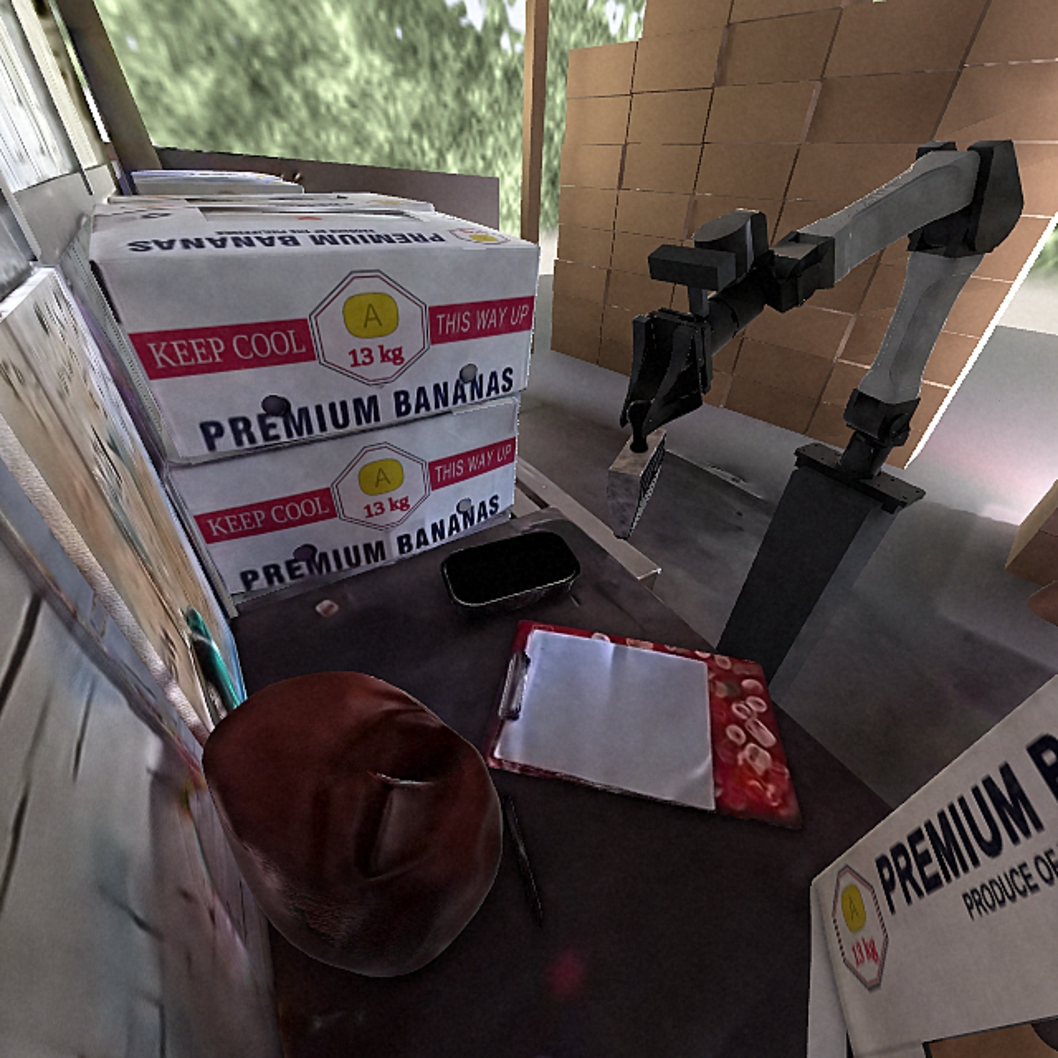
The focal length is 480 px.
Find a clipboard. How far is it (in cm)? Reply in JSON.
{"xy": [610, 693], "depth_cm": 62.5}
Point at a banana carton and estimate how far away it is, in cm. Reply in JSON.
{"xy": [409, 295], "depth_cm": 61.5}
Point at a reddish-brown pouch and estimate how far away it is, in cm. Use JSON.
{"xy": [311, 762], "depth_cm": 35.5}
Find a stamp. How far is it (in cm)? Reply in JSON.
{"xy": [632, 495], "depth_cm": 57.6}
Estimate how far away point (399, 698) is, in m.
0.419
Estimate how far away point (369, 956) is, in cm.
34.7
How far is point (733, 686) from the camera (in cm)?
64.0
